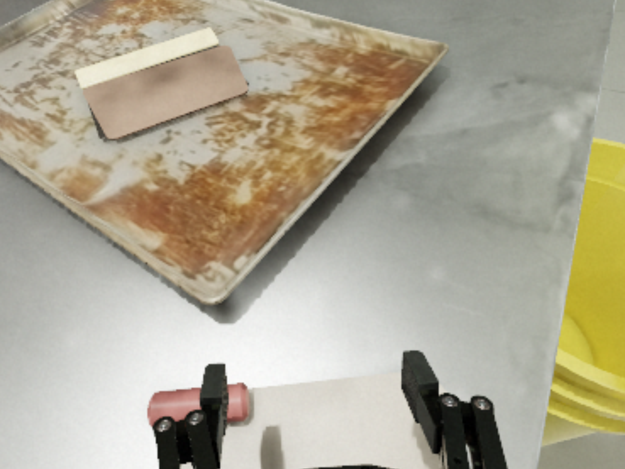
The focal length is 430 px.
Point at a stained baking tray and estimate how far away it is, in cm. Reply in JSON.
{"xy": [217, 173], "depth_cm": 34.4}
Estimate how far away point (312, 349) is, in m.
0.25
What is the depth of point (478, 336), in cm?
24.9
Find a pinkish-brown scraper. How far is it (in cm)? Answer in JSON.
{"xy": [149, 92], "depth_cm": 41.3}
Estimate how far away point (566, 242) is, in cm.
28.3
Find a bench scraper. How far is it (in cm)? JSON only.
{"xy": [114, 70], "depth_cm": 43.7}
